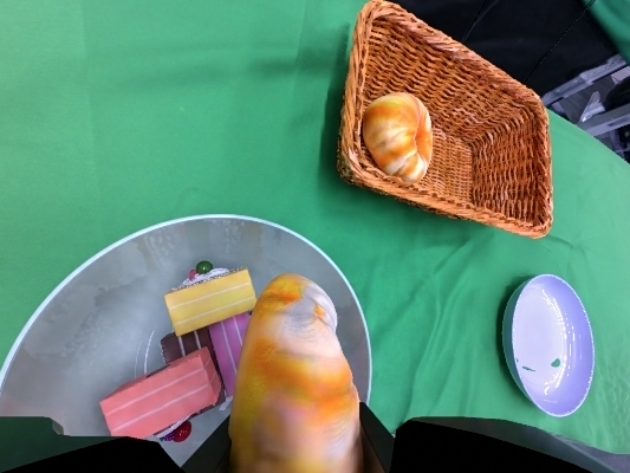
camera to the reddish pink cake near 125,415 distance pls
About 154 mm.
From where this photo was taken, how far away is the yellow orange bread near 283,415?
About 78 mm.
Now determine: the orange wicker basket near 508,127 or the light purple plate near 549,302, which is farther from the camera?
The light purple plate.
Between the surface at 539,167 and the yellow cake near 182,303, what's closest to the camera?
The yellow cake near 182,303.
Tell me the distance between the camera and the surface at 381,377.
About 290 mm.
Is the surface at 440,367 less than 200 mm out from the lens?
No.
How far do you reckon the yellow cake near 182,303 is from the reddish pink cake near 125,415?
About 73 mm.
